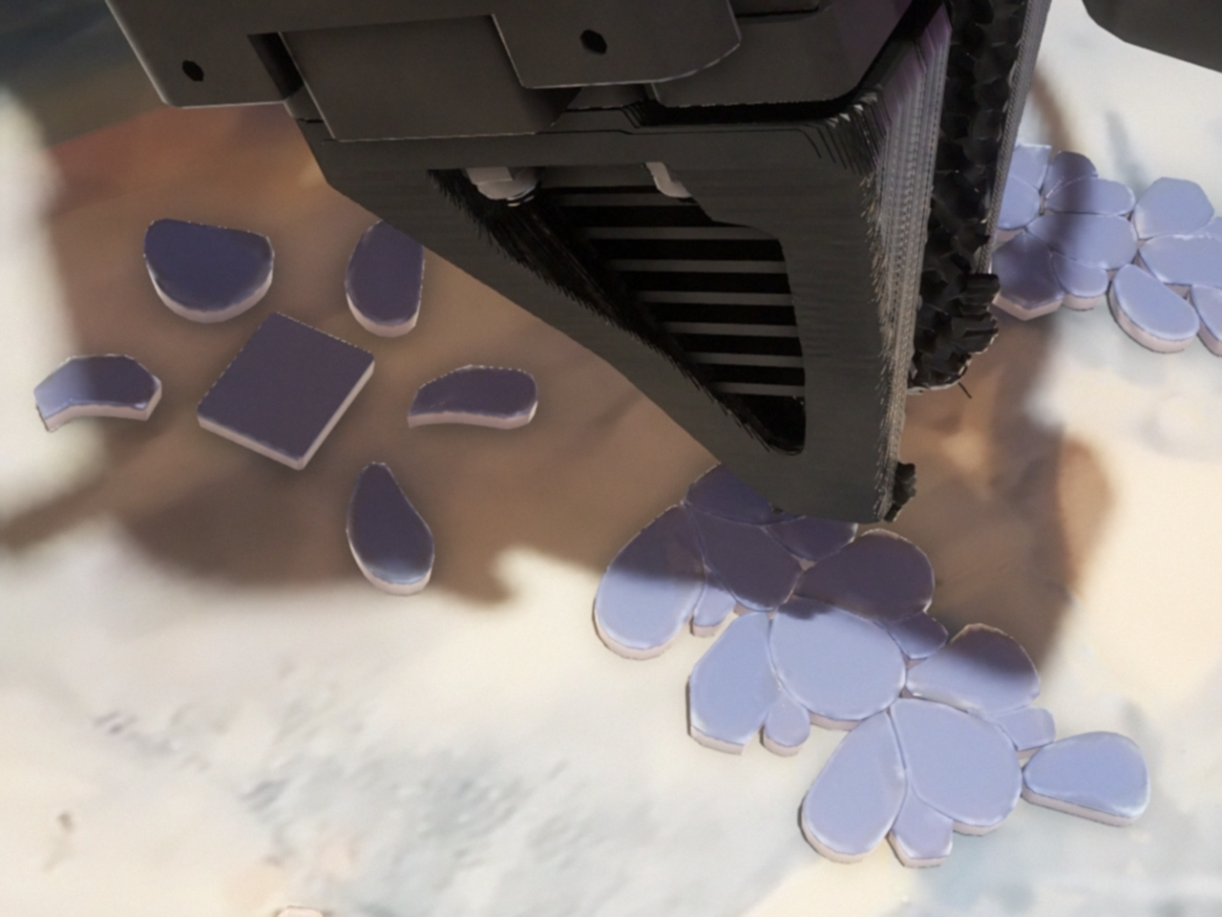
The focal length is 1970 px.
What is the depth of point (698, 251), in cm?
21.6
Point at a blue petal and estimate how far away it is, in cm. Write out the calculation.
Pixel: (1085, 776)
Edge pixels: (1032, 755), (1150, 788)
Size in the image = √((1150 - 1032)² + (788 - 755)²) = 123 px
Actual size ≈ 1.6 cm
Depth = focal length × actual size / size in the image = 1970 × 1.6 / 123 = 25.6 cm
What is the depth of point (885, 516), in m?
0.240
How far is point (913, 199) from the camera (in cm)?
19.3
